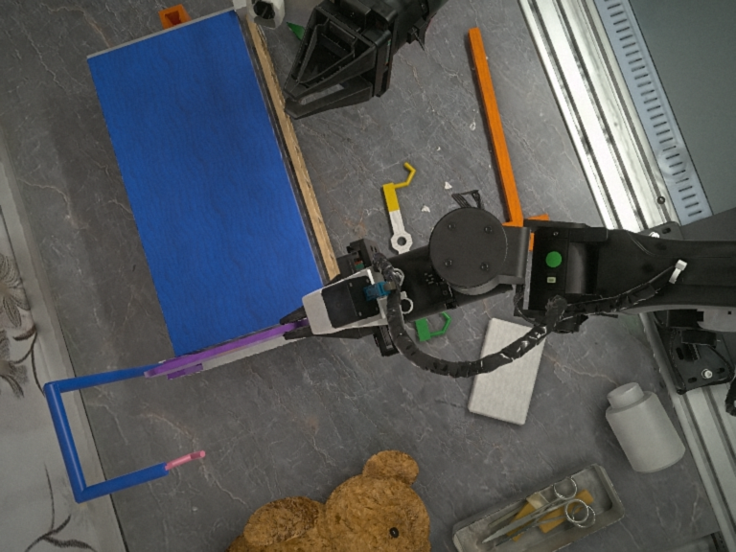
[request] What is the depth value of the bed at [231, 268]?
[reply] 76.5 centimetres
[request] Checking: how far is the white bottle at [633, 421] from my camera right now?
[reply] 77.1 centimetres
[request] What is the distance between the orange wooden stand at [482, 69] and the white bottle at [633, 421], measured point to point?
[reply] 46.8 centimetres
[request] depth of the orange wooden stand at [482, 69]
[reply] 85.6 centimetres
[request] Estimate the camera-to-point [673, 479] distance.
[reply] 82.5 centimetres
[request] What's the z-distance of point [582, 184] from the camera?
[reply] 85.5 centimetres
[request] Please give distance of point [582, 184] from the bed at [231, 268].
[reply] 45.2 centimetres
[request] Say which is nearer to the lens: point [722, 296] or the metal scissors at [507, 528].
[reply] point [722, 296]
